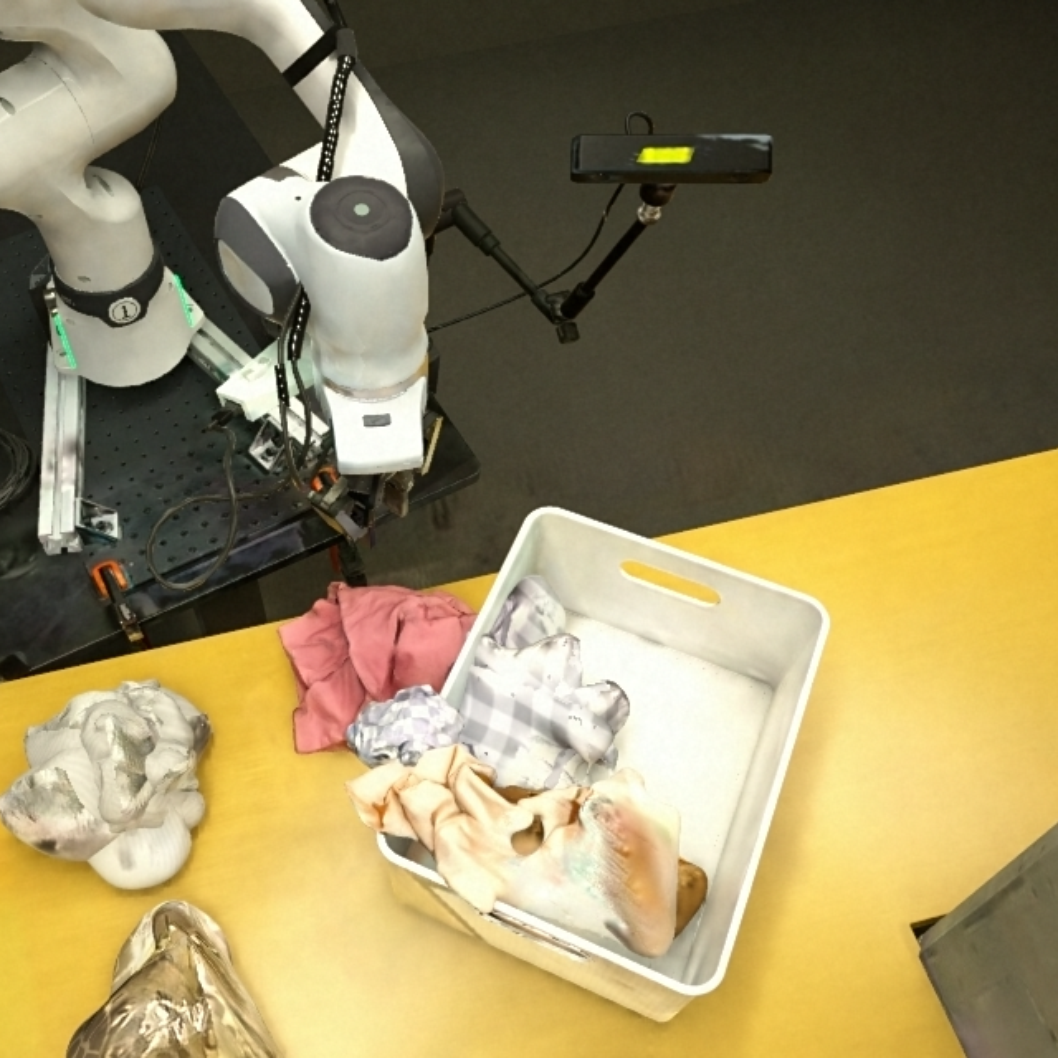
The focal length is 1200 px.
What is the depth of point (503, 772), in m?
1.10
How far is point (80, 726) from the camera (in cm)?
110.8
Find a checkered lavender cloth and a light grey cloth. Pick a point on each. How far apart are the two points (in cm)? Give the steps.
Checkered lavender cloth: pixel (533, 680), depth ≈ 111.2 cm
Light grey cloth: pixel (128, 822), depth ≈ 107.9 cm
Gap in the image plane ≈ 38.8 cm
Depth gap = 111.2 - 107.9 = 3.3 cm
Straight-line distance = sqrt(gap in the image plane^2 + depth gap^2) = sqrt(38.8^2 + 3.3^2) = 38.9 cm
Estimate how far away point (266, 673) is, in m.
1.26
